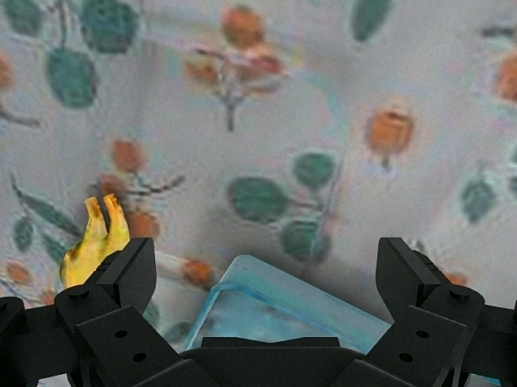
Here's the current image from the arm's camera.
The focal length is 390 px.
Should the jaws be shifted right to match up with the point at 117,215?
No

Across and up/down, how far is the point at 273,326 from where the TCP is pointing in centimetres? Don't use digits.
Right one centimetre / down ten centimetres

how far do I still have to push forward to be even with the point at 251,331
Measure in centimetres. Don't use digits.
Ten centimetres

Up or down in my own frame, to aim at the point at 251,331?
Down

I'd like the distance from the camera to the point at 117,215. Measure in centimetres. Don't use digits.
Twenty-five centimetres

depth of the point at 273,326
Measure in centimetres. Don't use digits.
Twenty-seven centimetres

